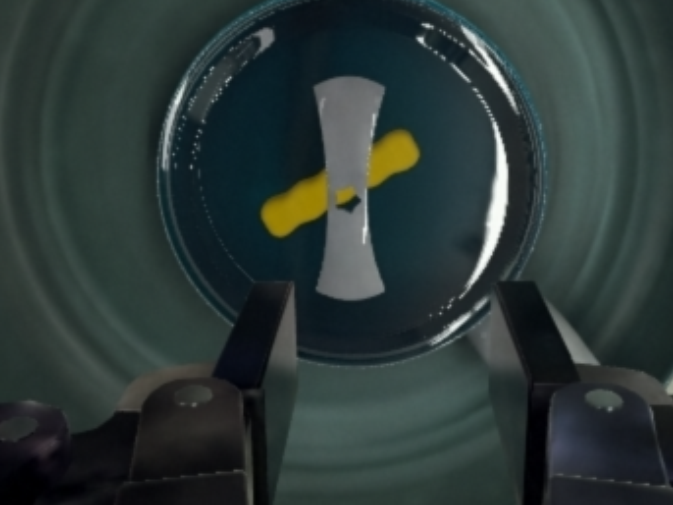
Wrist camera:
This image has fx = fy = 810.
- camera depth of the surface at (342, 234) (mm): 222
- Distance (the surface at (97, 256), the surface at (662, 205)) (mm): 186
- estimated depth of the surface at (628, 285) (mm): 267
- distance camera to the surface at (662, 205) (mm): 256
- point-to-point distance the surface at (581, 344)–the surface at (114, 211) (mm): 156
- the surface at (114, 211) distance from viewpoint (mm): 272
